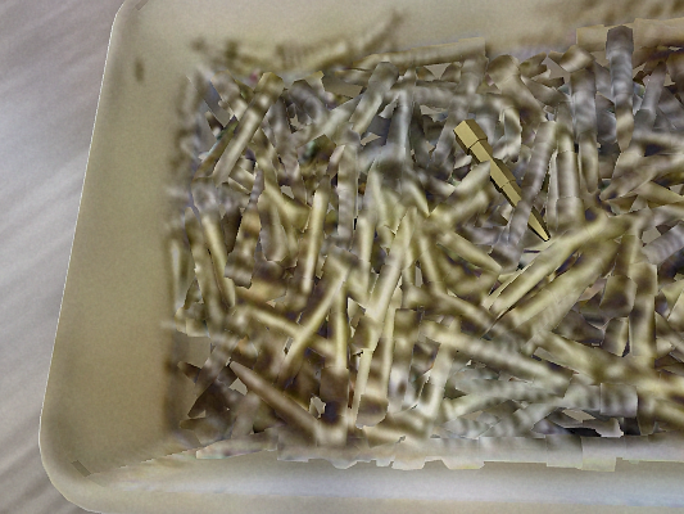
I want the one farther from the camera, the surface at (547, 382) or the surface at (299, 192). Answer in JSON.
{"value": "surface at (299, 192)"}
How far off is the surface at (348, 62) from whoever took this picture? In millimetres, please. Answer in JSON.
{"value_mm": 161}
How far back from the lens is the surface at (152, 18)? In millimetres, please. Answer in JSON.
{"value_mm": 147}
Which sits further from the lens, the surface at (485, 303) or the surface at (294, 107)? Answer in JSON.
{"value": "surface at (294, 107)"}
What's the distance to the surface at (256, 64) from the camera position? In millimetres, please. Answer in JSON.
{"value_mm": 163}
